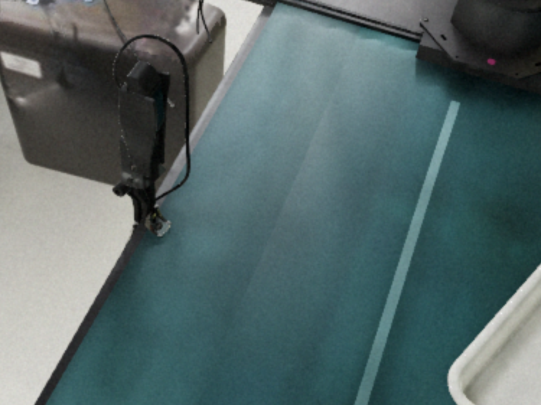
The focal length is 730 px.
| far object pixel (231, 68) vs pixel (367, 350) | Pixel (231, 68). |
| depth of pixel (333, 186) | 89 cm. |
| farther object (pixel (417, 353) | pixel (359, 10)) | Pixel (359, 10). |
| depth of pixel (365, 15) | 105 cm. |
